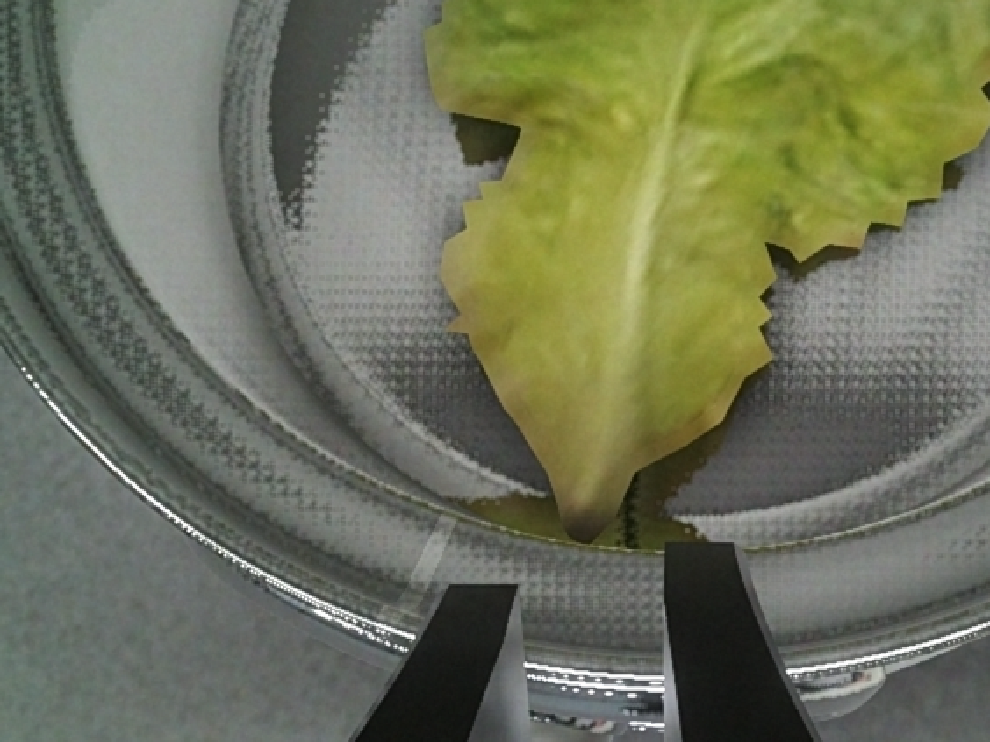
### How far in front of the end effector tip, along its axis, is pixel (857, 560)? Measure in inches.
2.2 in

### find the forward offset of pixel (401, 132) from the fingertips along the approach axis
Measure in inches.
7.0 in

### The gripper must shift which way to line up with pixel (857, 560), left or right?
right

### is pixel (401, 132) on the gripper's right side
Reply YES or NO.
NO

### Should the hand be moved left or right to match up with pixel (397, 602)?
left

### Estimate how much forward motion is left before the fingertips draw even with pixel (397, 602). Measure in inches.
2.0 in

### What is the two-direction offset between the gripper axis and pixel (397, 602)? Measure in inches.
1.2 in left and 1.5 in down

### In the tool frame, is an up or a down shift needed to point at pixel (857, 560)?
down

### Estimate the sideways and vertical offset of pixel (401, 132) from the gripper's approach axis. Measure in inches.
2.0 in left and 0.8 in down

